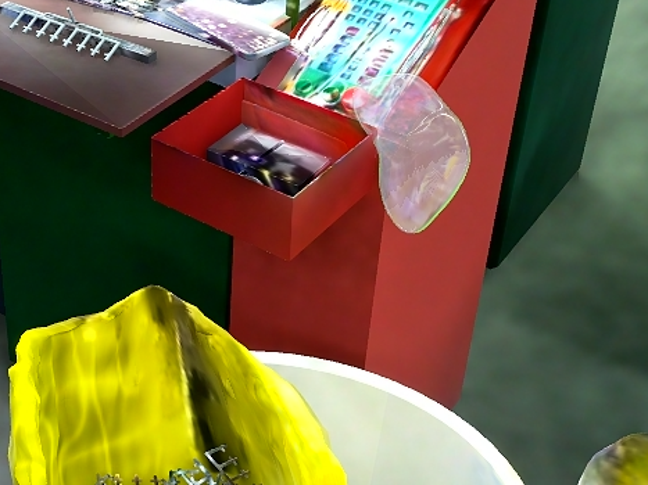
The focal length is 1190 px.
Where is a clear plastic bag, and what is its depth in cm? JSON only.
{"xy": [418, 140], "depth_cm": 136.6}
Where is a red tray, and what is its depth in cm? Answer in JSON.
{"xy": [201, 193], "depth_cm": 137.0}
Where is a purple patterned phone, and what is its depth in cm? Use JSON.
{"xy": [250, 47], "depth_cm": 148.6}
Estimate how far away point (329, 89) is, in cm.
149.4
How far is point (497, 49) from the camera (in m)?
1.624
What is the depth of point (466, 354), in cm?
205.3
